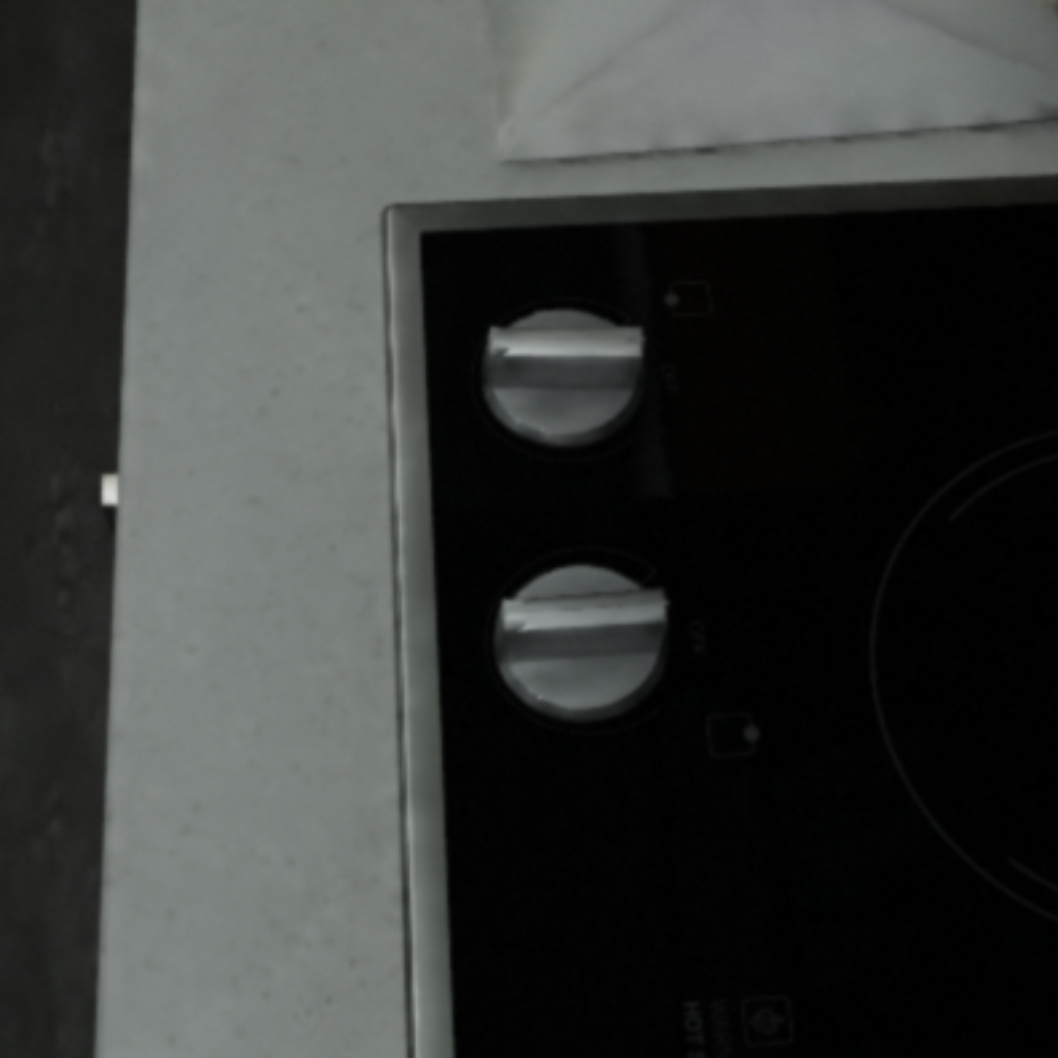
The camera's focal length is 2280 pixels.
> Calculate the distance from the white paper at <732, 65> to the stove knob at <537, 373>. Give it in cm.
12.4 cm
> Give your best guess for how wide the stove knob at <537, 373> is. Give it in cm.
4.1 cm
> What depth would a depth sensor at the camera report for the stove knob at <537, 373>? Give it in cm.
57.2 cm
